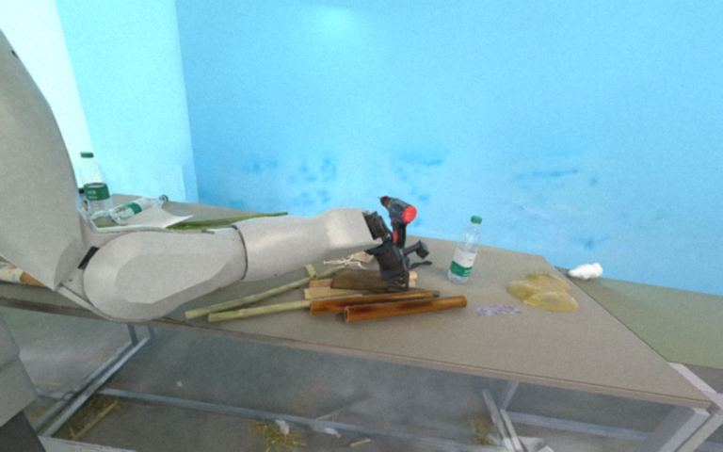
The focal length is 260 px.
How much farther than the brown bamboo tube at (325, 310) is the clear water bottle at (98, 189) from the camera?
The clear water bottle at (98, 189) is farther by 0.29 metres.
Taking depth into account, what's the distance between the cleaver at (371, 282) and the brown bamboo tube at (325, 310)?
About 0.18 metres, straight-line.
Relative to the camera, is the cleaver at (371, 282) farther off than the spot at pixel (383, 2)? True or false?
False
